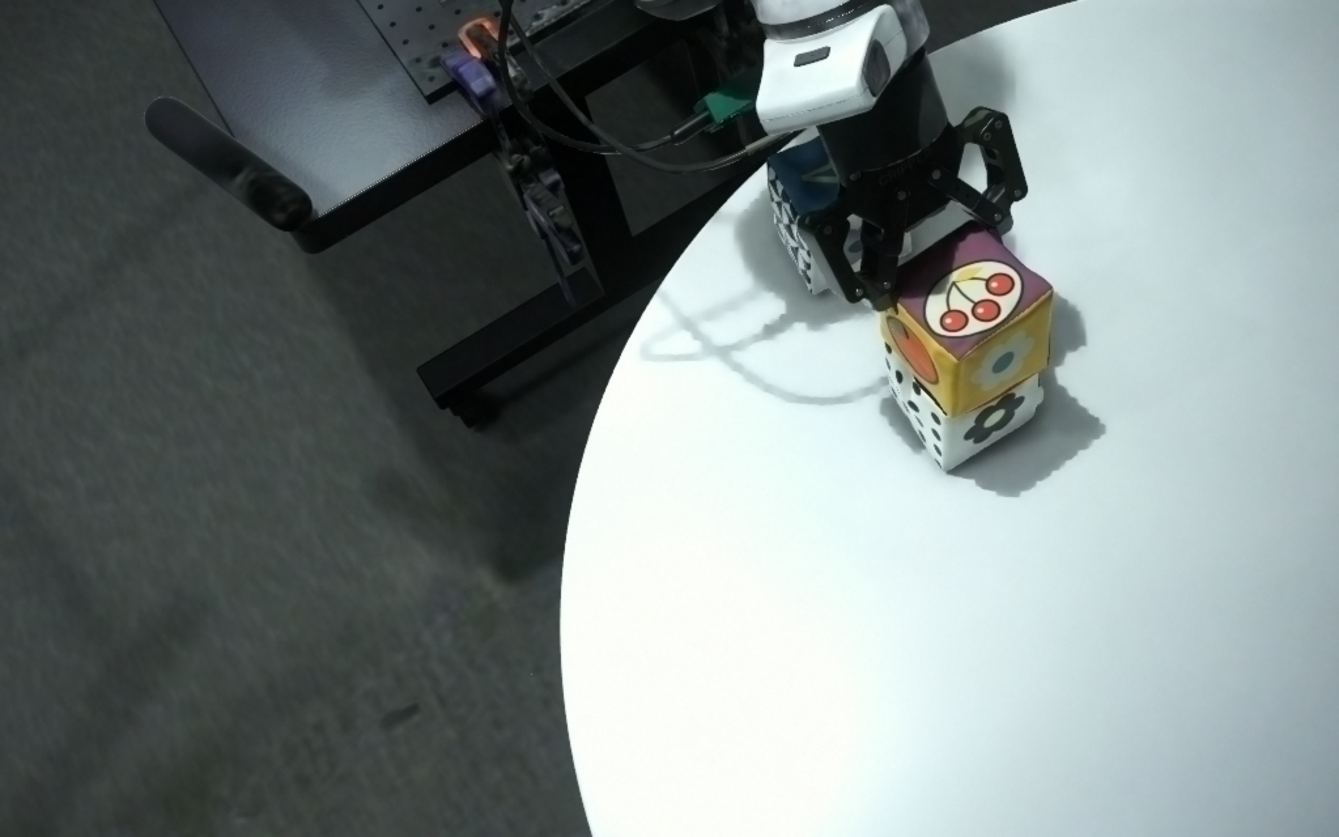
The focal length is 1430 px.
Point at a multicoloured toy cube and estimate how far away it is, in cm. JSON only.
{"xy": [985, 328], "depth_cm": 85.8}
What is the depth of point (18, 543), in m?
1.98
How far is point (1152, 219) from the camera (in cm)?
105.6
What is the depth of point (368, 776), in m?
1.74
